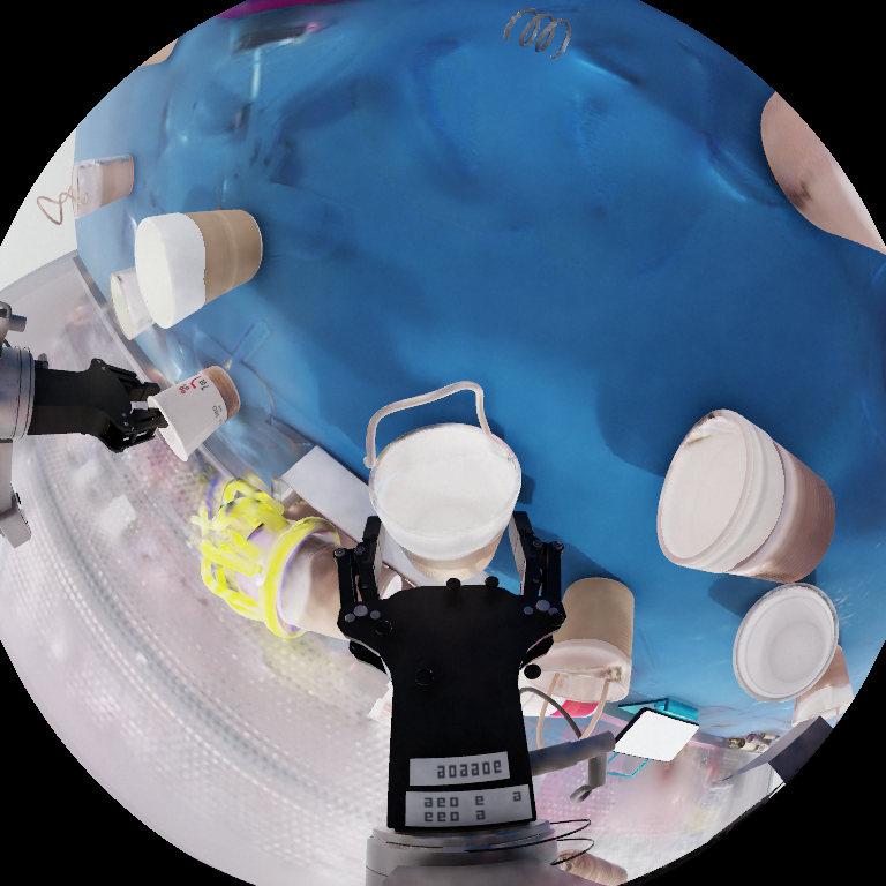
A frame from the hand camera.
Query: How far apart are the jaw tips and the white paper cup seen at (204, 406)? No need to be exact. Say it as you would aloud.
Result: twenty-three centimetres
Query: How far must the jaws travel forward to reach the level of the point at (487, 486)? No need to be exact. Say it as you would aloud.
Result: one centimetre
Query: whats the distance gripper tips -> the point at (483, 470)
No need to be exact. Say it as you would aloud.
Result: four centimetres
Query: Robot: what's my move to the point at (196, 271) in my own frame, on all axes? No need to be exact. Say it as you would aloud.
Result: left thirteen centimetres, up fifteen centimetres, forward one centimetre
Query: So if I just push forward from here, do I pass within 2.3 centimetres of the container seen at (451, 523)?
Result: yes
Query: Is the point at (487, 486) left or right of the robot hand?
Result: right
